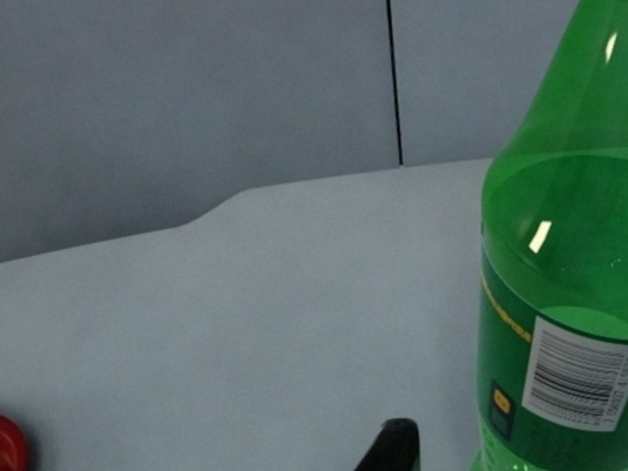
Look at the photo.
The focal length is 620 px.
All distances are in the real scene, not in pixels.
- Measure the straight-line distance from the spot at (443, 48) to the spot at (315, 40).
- Approx. 7.7 cm.
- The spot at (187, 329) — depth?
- Approx. 34.3 cm.
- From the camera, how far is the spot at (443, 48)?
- Approx. 36.2 cm.
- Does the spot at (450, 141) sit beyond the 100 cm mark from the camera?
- No.
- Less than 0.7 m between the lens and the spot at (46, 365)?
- Yes.
